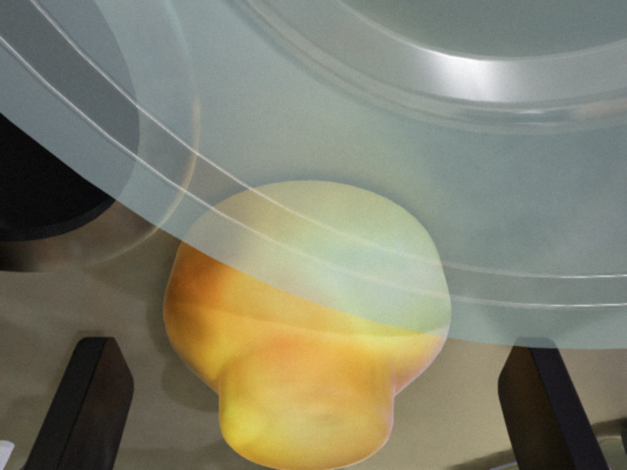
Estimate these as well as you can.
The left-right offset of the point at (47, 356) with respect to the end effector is 85 millimeters left.
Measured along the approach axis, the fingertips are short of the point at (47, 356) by 12 millimeters.
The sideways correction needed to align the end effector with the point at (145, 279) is 46 millimeters left.
